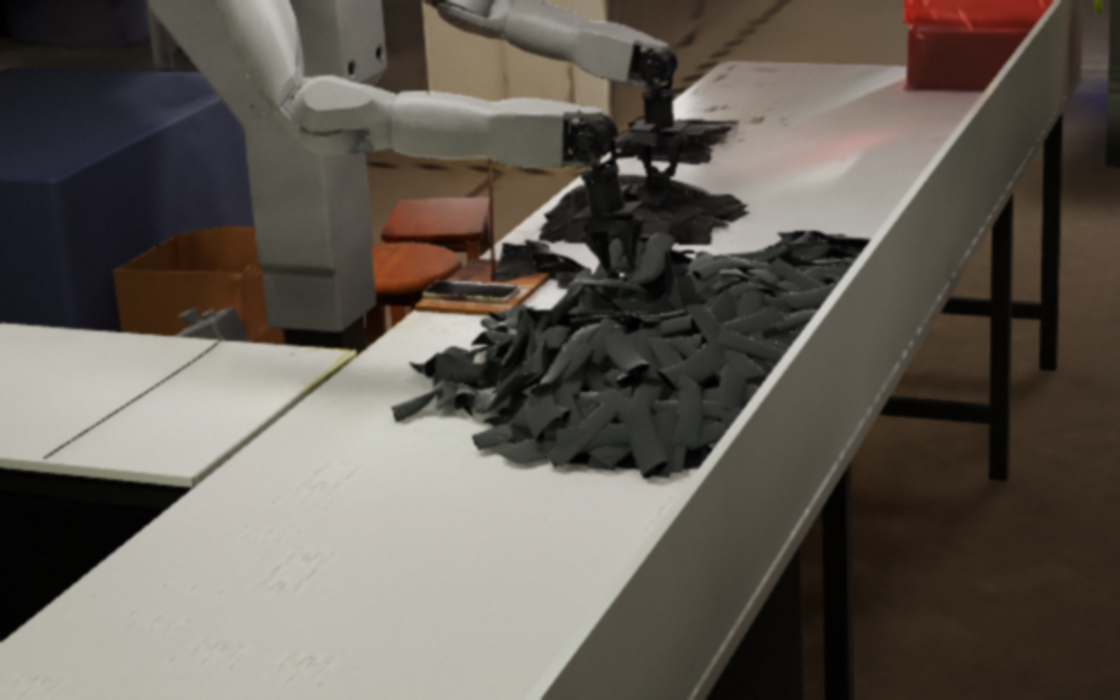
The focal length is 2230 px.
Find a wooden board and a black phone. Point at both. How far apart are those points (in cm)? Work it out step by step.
Wooden board: at (529, 287), depth ≈ 403.3 cm
Black phone: at (455, 289), depth ≈ 400.5 cm
Offset in the image plane ≈ 13.2 cm
Depth offset = 403.3 - 400.5 = 2.8 cm
Distance = sqrt(offset in the image plane^2 + depth offset^2) = sqrt(13.2^2 + 2.8^2) = 13.5 cm
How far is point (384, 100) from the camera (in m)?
3.553
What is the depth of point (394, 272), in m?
4.727
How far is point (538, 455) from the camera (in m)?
3.303
